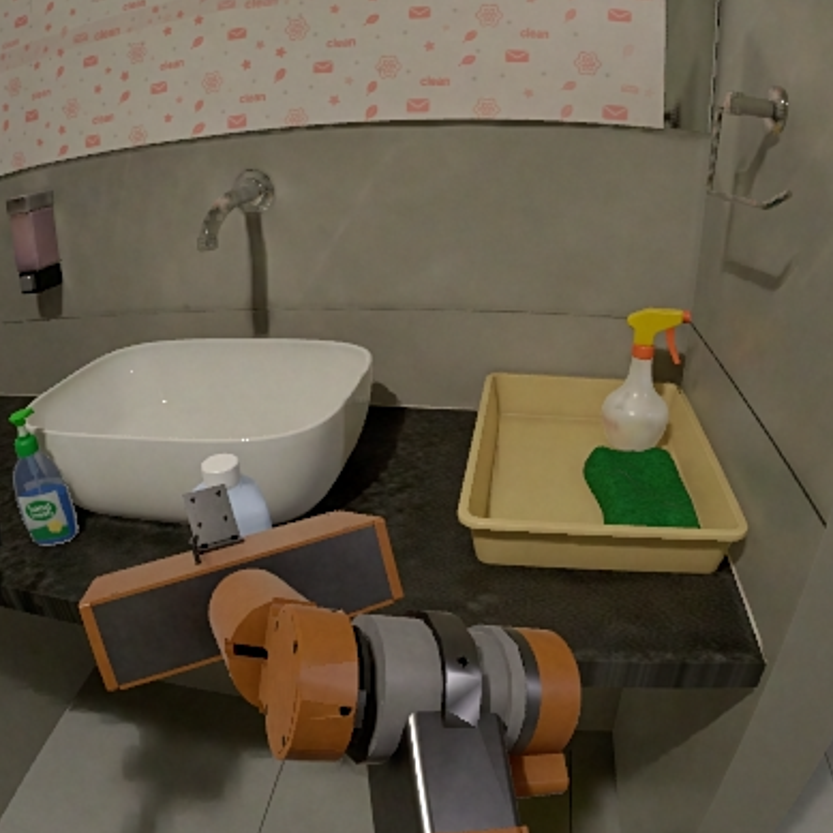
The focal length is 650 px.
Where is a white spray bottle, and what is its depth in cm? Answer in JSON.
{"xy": [630, 422], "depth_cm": 87.1}
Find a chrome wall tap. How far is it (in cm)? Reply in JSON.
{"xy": [249, 200], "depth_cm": 84.0}
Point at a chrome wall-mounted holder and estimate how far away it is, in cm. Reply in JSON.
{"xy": [737, 105], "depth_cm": 53.9}
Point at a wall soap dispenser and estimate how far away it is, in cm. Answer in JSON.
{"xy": [31, 251], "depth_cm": 84.2}
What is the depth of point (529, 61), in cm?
75.7
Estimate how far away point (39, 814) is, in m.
1.007
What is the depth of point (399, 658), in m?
0.171
